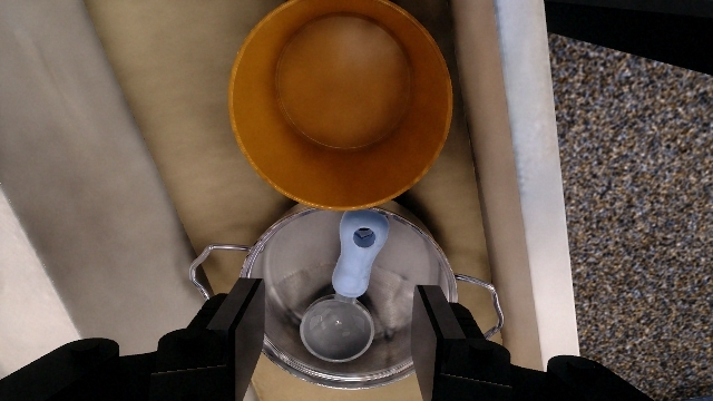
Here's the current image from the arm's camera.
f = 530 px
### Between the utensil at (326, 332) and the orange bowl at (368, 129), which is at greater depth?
The utensil.

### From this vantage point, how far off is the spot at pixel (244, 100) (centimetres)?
19.9cm.

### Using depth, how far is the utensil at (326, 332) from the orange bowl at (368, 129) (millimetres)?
109mm.

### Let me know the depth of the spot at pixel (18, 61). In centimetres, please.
17.1cm.

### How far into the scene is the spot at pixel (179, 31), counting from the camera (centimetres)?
22.3cm.

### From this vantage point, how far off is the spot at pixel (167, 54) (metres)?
0.227m.

